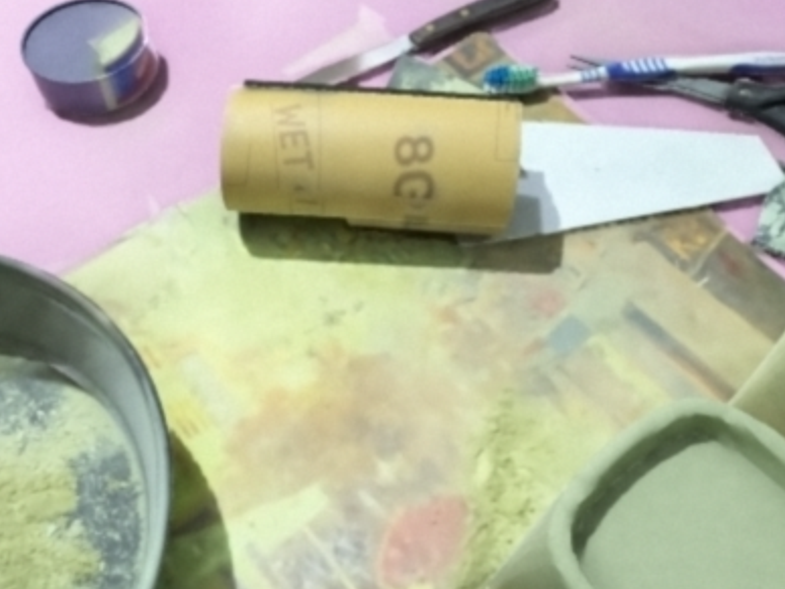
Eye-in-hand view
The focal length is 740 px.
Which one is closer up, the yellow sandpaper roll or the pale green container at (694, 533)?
The pale green container.

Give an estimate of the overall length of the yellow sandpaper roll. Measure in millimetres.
That's around 130 mm.

